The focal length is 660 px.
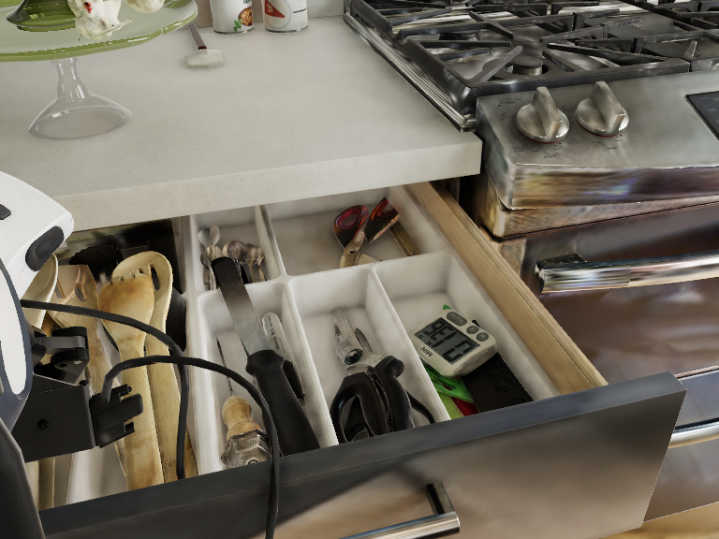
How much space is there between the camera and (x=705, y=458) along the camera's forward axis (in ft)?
3.54

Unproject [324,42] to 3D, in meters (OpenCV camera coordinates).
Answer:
(-0.056, -0.361, 1.050)

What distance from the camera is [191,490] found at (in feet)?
1.28

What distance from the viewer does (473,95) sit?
71.4 centimetres

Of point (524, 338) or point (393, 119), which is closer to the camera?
point (524, 338)

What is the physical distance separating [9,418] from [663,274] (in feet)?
2.23

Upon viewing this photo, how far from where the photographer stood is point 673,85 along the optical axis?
2.439ft

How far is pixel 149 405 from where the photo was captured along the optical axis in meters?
0.52

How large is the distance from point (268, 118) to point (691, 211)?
0.51m

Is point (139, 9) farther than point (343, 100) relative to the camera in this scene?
No

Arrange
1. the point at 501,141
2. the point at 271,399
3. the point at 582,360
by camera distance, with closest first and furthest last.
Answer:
the point at 582,360 → the point at 271,399 → the point at 501,141

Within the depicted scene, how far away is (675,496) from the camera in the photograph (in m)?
1.12

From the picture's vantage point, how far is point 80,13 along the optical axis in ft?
2.14

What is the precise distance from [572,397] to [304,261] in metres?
0.43

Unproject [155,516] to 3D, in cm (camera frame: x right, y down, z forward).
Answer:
(-11.8, 14.3, 38.1)

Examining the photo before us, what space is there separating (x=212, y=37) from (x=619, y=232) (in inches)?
28.43

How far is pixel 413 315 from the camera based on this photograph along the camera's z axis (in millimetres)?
707
